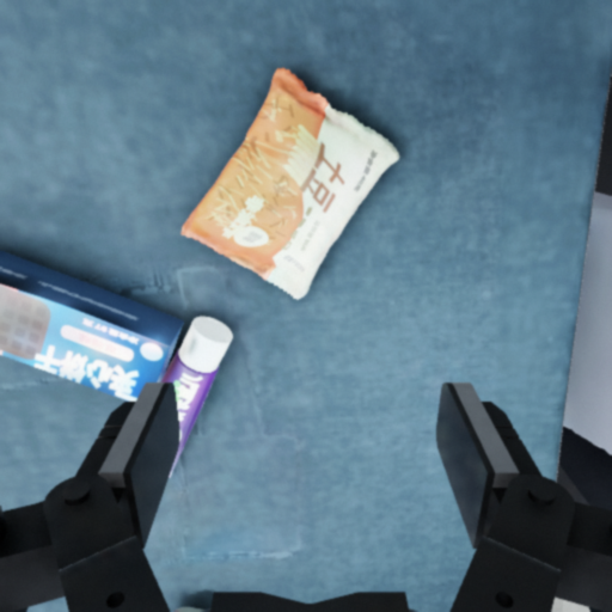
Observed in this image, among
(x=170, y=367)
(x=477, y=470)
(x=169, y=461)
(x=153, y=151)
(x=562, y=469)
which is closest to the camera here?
(x=477, y=470)

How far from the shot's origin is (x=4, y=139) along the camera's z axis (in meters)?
0.360

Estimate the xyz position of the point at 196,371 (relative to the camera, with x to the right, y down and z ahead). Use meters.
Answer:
(-0.083, 0.049, 0.391)

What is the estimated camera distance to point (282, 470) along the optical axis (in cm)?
46.3

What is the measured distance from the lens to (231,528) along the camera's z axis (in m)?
0.486

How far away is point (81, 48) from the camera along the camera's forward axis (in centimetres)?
34.1

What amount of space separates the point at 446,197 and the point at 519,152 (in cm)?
5.9

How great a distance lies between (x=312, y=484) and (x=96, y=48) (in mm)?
384

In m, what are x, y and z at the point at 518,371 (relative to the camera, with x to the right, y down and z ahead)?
(0.177, 0.054, 0.432)

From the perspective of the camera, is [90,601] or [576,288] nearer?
[90,601]

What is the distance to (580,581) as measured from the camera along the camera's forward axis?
9.8 centimetres

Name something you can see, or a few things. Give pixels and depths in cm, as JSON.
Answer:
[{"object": "orange snack pack", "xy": [261, 208], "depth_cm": 35.4}]

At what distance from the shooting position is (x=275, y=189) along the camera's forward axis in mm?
351

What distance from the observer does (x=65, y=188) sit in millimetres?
372

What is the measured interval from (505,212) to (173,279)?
0.835ft

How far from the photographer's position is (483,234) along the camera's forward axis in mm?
391

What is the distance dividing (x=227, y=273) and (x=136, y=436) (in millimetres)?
286

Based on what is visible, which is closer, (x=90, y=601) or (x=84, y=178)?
(x=90, y=601)
